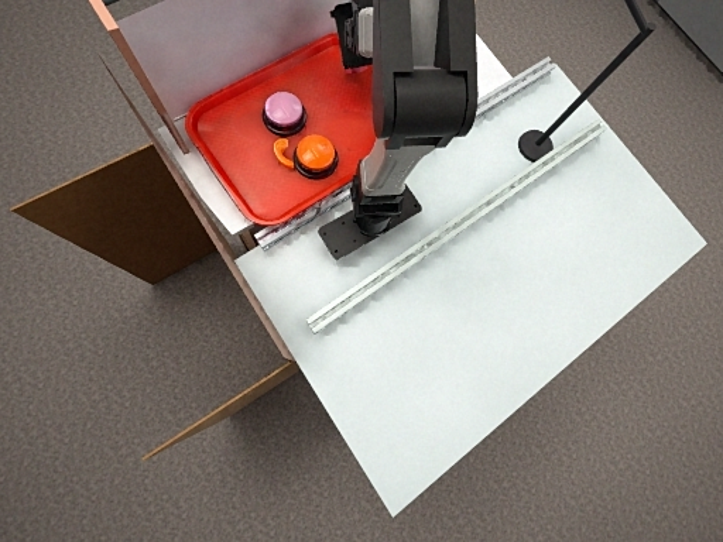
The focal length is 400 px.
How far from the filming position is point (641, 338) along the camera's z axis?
5.127 feet

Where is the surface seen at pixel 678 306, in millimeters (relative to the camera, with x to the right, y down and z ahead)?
(1295, 147, 1614)

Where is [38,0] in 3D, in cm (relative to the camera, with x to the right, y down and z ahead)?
(-134.2, -112.4, 164.3)

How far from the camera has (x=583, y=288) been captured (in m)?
0.81

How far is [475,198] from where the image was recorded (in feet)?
2.73

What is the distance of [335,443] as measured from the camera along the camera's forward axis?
1.35 meters

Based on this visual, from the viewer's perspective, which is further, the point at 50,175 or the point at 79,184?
the point at 50,175

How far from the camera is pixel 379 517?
1305 mm

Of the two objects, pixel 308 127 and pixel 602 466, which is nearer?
pixel 308 127

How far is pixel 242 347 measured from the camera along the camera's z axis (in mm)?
1390

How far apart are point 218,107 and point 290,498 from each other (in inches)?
46.58

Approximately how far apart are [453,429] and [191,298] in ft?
3.48

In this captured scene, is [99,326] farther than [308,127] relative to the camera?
Yes

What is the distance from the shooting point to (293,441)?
1333 millimetres

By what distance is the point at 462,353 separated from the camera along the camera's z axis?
0.75 m

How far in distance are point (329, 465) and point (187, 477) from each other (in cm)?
45.9

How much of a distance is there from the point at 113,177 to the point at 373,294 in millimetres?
604
